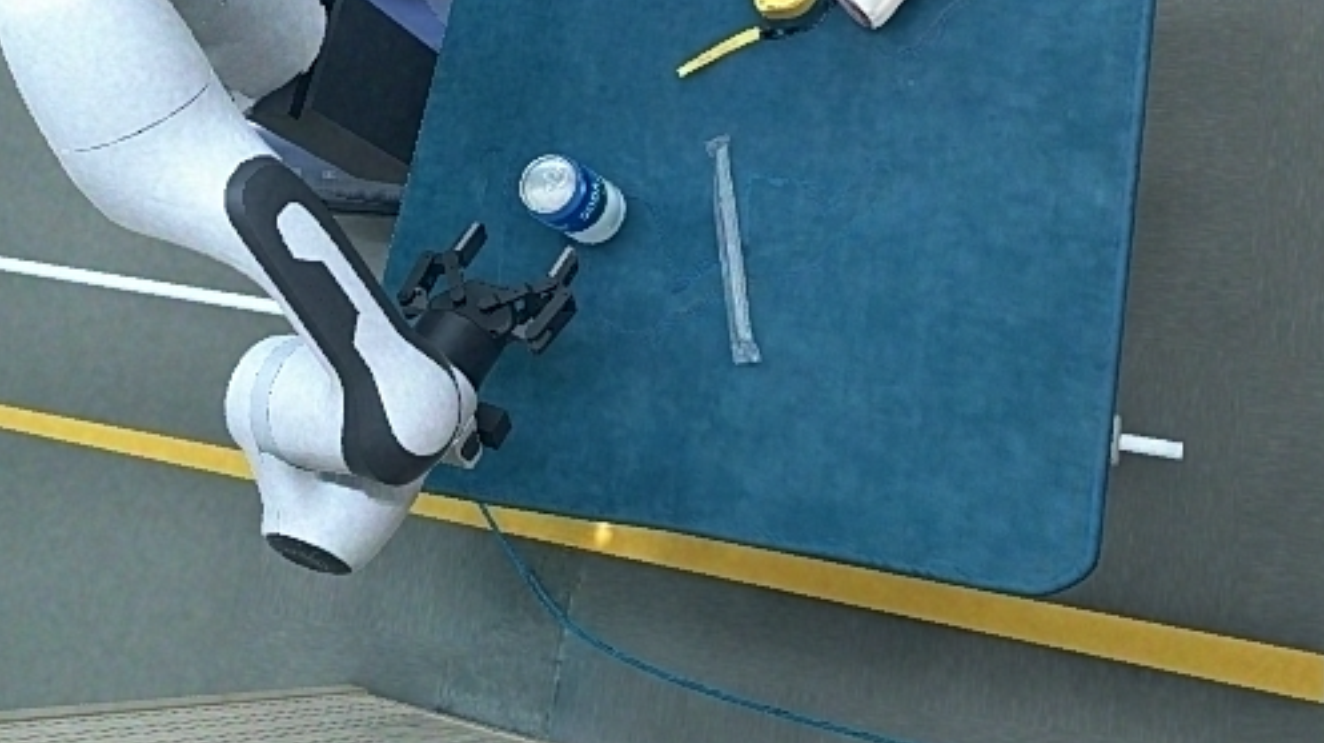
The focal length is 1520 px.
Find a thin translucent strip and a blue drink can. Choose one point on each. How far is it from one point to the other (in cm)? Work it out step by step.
Thin translucent strip: pixel (741, 344), depth ≈ 138.0 cm
Blue drink can: pixel (560, 182), depth ≈ 135.5 cm
Offset across the image ≈ 21.9 cm
Depth offset = 138.0 - 135.5 = 2.5 cm
Distance = √(offset across the image² + depth offset²) = √(21.9² + 2.5²) = 22.0 cm
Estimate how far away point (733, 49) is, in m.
1.478
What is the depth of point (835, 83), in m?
1.442
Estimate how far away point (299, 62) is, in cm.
156.4
